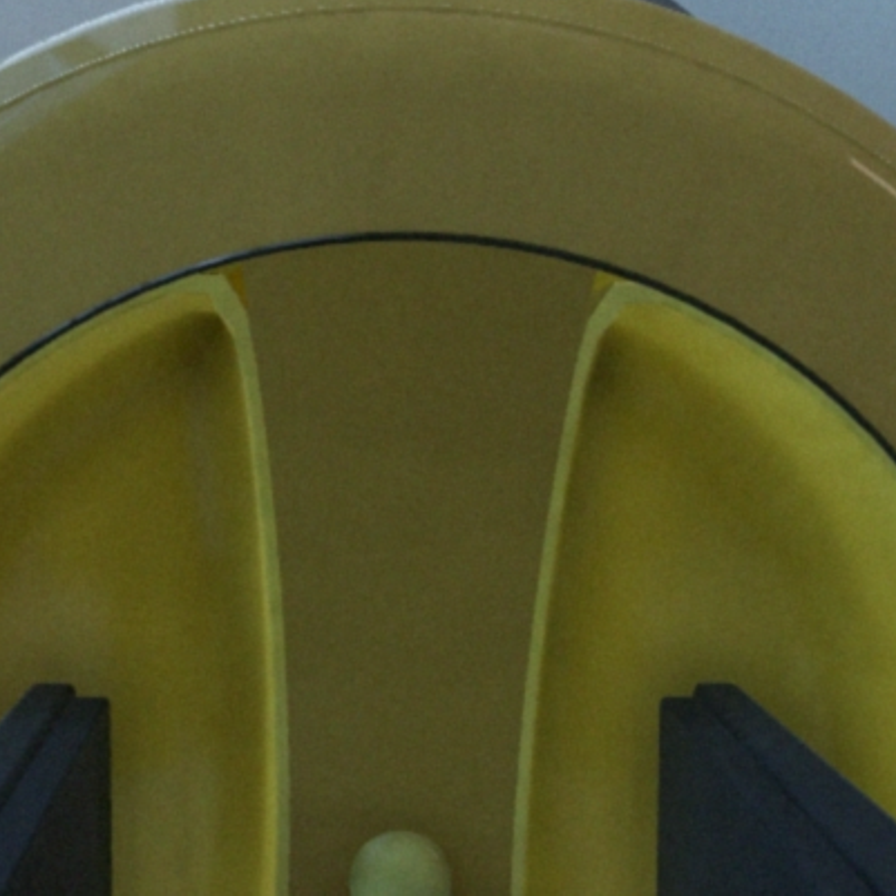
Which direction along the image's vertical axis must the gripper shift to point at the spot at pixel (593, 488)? up
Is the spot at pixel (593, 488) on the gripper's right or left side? right
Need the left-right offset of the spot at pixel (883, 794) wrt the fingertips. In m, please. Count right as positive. 0.048
